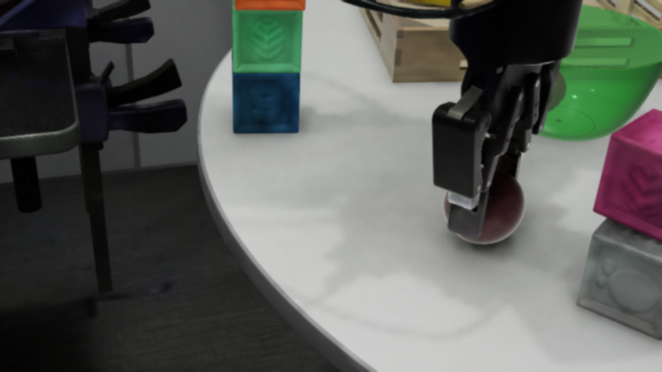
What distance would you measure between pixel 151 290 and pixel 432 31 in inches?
42.53

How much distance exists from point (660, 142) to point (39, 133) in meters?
0.425

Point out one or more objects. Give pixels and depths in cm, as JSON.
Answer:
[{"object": "blue cube", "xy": [275, 93], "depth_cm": 69.2}, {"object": "green cube", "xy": [263, 40], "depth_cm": 66.9}]

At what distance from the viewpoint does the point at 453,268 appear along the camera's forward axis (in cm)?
55.9

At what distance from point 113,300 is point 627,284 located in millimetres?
1324

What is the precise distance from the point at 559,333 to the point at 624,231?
7.2 cm

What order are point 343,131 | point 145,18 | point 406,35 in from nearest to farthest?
point 343,131, point 406,35, point 145,18

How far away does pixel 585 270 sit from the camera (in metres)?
0.515

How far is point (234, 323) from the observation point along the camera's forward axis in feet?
5.348

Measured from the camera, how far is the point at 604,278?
1.682 ft

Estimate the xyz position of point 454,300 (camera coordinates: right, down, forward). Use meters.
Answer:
(0.076, 0.071, 0.529)

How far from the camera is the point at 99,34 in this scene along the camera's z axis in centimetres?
102.2

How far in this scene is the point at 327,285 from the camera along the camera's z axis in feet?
1.762

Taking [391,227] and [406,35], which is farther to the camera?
[406,35]

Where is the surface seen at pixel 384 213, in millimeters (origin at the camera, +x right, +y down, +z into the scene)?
(38, 19, 612)

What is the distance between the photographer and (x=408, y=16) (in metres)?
0.430

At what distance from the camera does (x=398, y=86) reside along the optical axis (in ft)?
2.634

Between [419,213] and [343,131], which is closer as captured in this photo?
[419,213]
